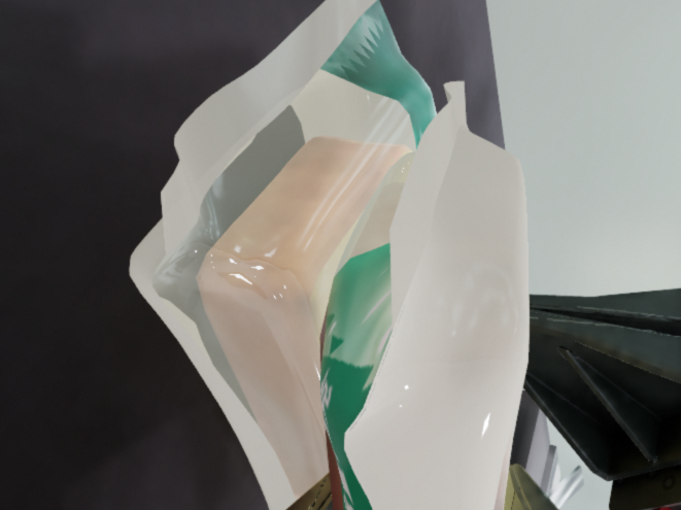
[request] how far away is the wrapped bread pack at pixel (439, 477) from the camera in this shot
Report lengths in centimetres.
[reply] 9 centimetres
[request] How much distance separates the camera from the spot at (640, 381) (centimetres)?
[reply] 19 centimetres
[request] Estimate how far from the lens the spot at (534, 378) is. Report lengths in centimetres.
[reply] 21 centimetres
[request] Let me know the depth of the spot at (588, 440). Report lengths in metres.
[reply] 0.21 metres
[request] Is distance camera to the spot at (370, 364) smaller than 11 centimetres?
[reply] Yes
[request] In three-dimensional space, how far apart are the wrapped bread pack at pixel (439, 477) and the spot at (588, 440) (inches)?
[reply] 6 inches
